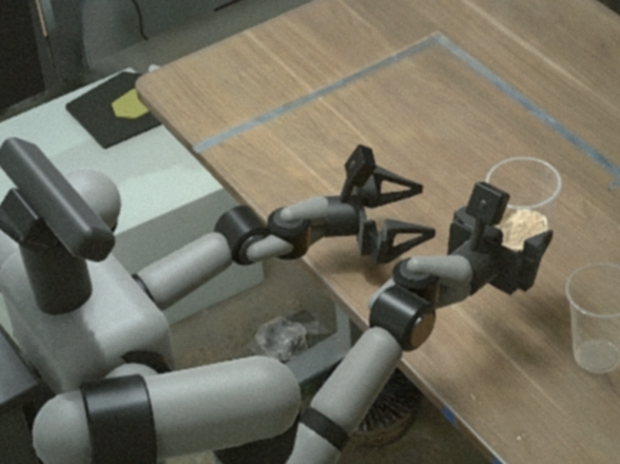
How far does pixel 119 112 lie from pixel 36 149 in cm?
176.2

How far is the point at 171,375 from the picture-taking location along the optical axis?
4.694 ft

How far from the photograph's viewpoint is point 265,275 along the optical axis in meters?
3.293

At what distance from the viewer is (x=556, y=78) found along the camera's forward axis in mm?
2339

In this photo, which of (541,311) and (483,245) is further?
(541,311)

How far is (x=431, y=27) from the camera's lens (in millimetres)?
2457

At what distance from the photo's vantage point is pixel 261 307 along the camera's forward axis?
3224mm

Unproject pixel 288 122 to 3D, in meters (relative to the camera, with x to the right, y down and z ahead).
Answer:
(-0.033, -0.171, 2.304)

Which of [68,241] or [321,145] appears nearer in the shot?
[68,241]

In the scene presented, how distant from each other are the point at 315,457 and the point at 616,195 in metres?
0.695

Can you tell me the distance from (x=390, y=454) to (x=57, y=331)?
1542 millimetres

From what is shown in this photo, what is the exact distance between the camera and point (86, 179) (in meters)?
1.673

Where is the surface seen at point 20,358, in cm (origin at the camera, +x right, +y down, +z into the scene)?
(-29.2, 12.8, 150.0)

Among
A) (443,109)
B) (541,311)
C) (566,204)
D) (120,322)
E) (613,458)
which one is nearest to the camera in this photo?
(120,322)

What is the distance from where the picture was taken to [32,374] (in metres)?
1.483

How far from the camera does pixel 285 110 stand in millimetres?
2324

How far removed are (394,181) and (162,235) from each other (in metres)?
1.062
